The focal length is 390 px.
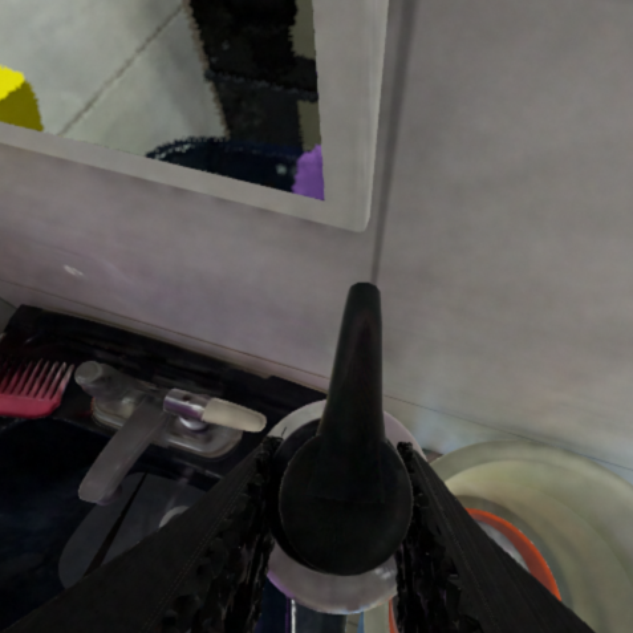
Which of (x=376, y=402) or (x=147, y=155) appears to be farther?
(x=147, y=155)

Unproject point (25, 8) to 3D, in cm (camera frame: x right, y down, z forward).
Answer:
(-7.3, -7.9, 10.8)

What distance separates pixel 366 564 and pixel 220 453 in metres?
0.347

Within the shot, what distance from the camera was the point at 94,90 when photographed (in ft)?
0.409

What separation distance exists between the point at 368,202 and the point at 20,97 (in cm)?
12.1

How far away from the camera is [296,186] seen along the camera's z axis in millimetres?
129

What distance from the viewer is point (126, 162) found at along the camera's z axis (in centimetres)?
15.2

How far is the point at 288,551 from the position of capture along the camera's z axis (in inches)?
2.92

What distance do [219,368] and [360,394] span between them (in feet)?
1.140

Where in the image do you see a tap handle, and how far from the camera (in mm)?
[179, 402], 320 mm

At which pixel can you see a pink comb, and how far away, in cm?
[23, 402], 41.3 cm

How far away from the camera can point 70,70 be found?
0.121 meters

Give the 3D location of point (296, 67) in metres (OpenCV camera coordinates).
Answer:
(-0.004, -0.059, 0.093)

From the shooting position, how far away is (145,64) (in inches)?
4.30

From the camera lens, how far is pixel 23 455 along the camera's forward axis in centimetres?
44.1

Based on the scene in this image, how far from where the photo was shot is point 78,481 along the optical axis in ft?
1.633

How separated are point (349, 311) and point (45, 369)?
45.7 cm

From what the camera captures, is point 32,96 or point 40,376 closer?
point 32,96

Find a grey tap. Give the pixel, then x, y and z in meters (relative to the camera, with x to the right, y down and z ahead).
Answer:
(145, 425), at (-0.147, 0.096, 0.356)

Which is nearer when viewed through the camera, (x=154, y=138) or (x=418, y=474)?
(x=418, y=474)
